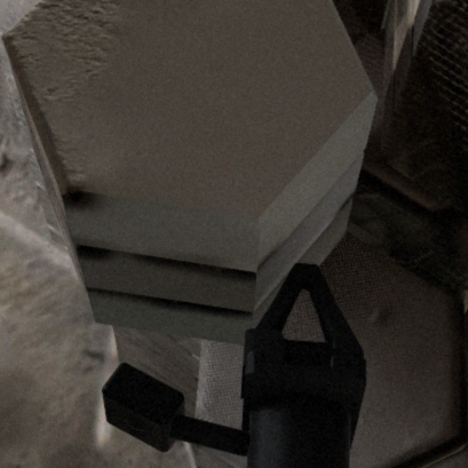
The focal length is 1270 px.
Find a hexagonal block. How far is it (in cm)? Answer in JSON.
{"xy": [169, 109], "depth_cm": 74.7}
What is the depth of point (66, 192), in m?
0.725
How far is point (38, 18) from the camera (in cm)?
75.8
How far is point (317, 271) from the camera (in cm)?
76.2
